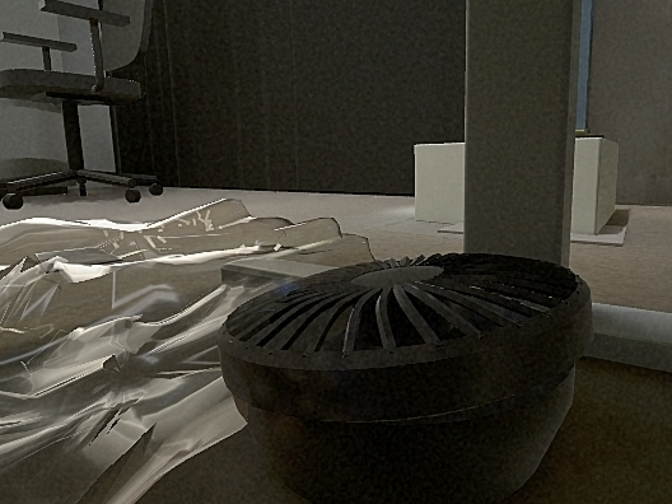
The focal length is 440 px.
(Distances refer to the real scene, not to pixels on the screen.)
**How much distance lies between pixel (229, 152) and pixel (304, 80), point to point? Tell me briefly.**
~0.63m

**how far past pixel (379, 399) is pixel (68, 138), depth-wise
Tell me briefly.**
1.70m more distance.

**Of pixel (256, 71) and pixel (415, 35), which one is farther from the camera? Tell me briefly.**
Pixel (256, 71) is further away.

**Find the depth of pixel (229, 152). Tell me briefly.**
The camera is 2.35m from pixel (229, 152).

